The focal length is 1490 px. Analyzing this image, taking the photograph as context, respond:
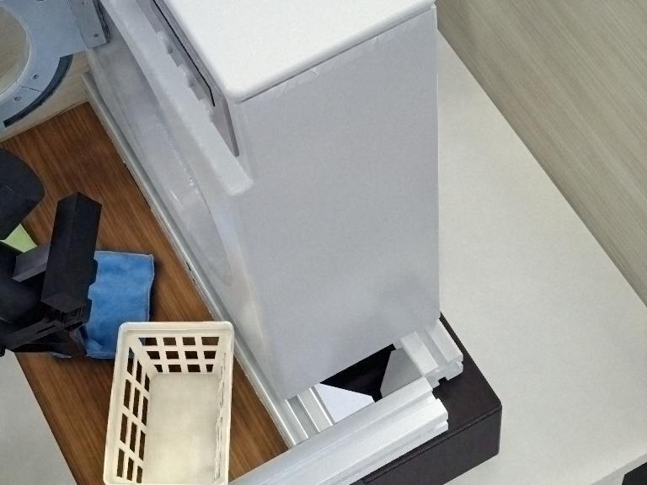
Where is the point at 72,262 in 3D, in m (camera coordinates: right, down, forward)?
(-0.193, 0.015, 1.142)

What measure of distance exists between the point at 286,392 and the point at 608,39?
15.67 inches

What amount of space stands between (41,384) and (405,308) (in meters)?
0.34

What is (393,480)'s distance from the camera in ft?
4.25

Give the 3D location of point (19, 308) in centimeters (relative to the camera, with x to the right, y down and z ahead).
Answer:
(-24.5, 5.3, 119.8)

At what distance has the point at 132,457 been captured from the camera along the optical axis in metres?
1.25

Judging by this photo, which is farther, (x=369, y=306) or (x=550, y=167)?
(x=550, y=167)

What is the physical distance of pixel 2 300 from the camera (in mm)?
1187

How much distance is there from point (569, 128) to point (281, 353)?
410 millimetres

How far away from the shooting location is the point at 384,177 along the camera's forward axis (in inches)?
40.47

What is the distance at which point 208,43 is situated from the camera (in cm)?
88.6

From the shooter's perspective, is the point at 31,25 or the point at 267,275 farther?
the point at 31,25

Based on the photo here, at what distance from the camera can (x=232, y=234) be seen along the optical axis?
40.06 inches

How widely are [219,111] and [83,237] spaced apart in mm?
282

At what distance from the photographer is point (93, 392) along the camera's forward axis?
1.31 meters

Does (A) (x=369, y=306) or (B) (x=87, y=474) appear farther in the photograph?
(B) (x=87, y=474)

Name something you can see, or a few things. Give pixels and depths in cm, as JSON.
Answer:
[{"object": "cream plastic basket", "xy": [184, 434], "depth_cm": 128.0}]

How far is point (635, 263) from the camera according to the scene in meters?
1.42
